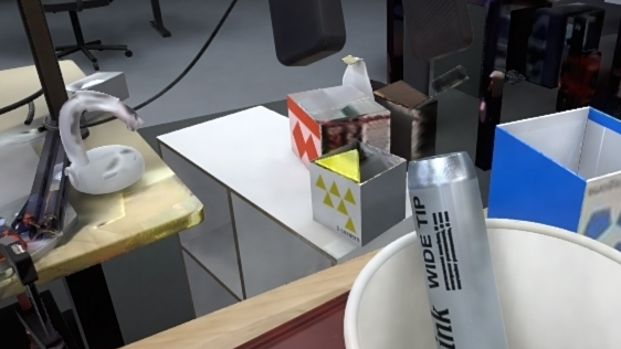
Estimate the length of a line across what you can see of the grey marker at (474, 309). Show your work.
True span ~ 2.0 cm
Edges: (432, 318), (500, 305)
Apparent span = sqrt((500 - 432)**2 + (318 - 305)**2) = 69 px
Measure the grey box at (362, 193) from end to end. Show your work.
True span ~ 16.1 cm
Edges: (311, 193), (406, 193)
Apparent span = 406 - 311 = 95 px
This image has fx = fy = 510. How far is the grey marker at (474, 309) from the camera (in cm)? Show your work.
Distance from the camera = focal length * true span / apparent span = 510 * 2.0 / 69 = 14.8 cm
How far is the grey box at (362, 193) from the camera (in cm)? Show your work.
Distance from the camera = focal length * true span / apparent span = 510 * 16.1 / 95 = 86.4 cm
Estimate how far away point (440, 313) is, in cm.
14.5
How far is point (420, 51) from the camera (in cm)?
16.9
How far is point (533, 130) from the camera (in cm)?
38.5
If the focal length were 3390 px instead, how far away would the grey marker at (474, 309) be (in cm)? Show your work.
Distance from the camera = focal length * true span / apparent span = 3390 * 2.0 / 69 = 98.3 cm
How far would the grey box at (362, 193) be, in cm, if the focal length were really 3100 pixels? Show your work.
Distance from the camera = focal length * true span / apparent span = 3100 * 16.1 / 95 = 525.4 cm
